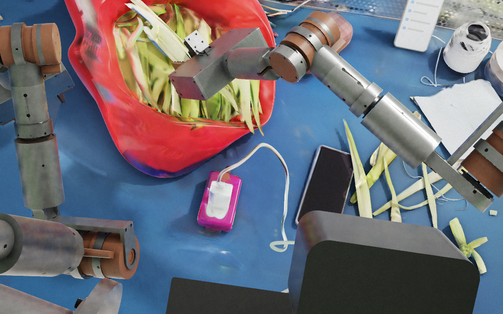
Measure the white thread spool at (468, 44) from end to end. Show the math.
Real span ≈ 10.8 cm
Endpoints: (451, 68), (484, 24)
Span in pixels = √((484 - 451)² + (68 - 24)²) = 55 px
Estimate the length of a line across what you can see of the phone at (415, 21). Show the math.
Real span ≈ 7.1 cm
Endpoints: (401, 17), (434, 28)
Span in pixels = √((434 - 401)² + (28 - 17)²) = 35 px
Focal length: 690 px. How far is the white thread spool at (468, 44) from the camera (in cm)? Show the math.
Distance from the camera = focal length · real span / span in pixels = 690 · 10.8 / 55 = 135.5 cm
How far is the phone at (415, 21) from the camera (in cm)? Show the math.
Distance from the camera = focal length · real span / span in pixels = 690 · 7.1 / 35 = 140.0 cm
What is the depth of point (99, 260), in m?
0.972
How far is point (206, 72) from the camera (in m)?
1.052
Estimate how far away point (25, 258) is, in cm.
82.0
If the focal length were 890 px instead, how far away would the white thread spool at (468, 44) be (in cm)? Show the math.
Distance from the camera = focal length · real span / span in pixels = 890 · 10.8 / 55 = 174.8 cm
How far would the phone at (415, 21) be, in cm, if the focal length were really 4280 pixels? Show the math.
Distance from the camera = focal length · real span / span in pixels = 4280 · 7.1 / 35 = 868.2 cm
